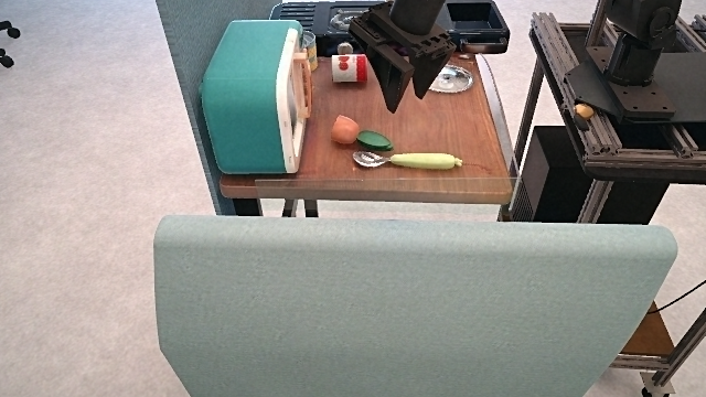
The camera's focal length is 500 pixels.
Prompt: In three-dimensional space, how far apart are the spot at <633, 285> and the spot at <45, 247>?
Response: 1.62 m

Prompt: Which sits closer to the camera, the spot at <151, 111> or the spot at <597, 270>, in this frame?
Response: the spot at <597, 270>

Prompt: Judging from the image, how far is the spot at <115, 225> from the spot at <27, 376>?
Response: 0.52 m

